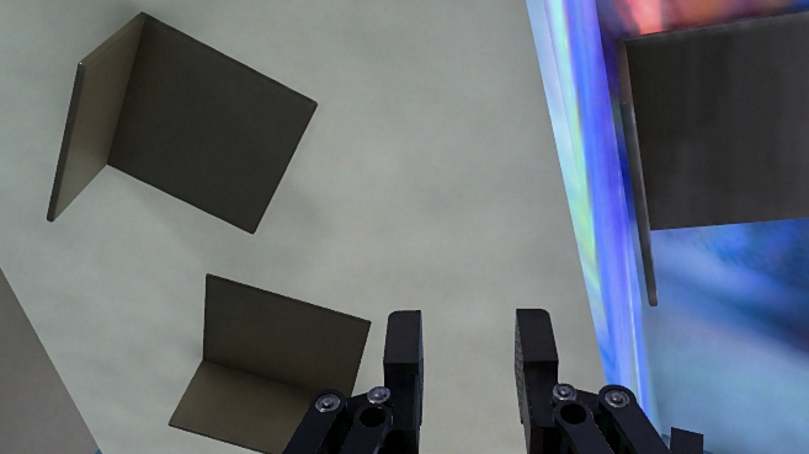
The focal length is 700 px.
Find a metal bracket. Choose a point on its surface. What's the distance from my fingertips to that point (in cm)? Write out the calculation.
Where the fingertips would meet: pixel (468, 346), depth: about 16.7 cm
Metal bracket: pixel (230, 386), depth: about 35.5 cm
Forward = object depth - fingertip depth = 35.5 - 16.7 = 18.8 cm
Right of the fingertips: about -11.5 cm
Down from the fingertips: about 7.5 cm
Total distance = sqrt(forward^2 + right^2 + down^2) = sqrt(18.8^2 + (-11.5)^2 + 7.5^2) = 23.3 cm
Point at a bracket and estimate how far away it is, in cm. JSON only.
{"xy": [179, 108], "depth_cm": 26.9}
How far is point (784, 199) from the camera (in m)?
0.241
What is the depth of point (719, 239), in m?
0.260
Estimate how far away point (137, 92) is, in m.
0.268
